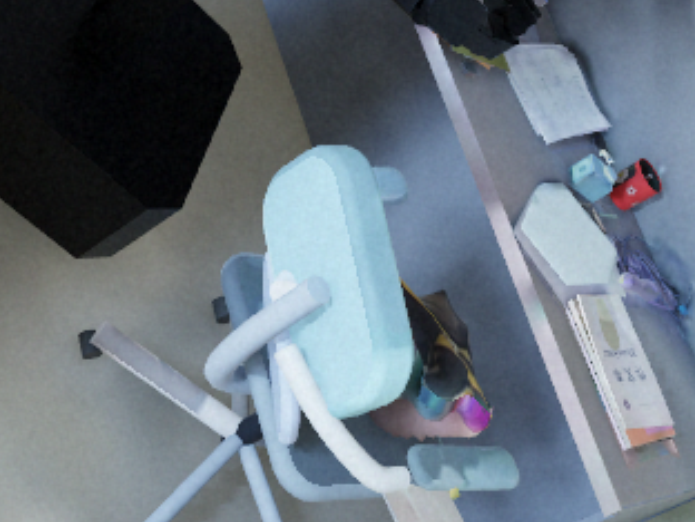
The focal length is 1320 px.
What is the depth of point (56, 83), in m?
2.398
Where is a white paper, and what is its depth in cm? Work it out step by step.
Location: (569, 253)
Edge pixels: (534, 196), (604, 282)
Size in pixels = √((604 - 534)² + (282 - 196)²) = 111 px
Real size ≈ 21.8 cm
Distance = focal length × real size / size in pixels = 1320 × 21.8 / 111 = 259.2 cm
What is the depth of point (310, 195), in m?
2.107
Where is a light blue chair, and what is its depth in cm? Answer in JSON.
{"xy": [337, 250], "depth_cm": 205.1}
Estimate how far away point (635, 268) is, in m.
2.746
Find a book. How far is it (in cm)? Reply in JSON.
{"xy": [633, 440], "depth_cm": 236.6}
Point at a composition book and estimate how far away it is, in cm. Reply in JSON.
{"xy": [644, 398], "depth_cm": 247.1}
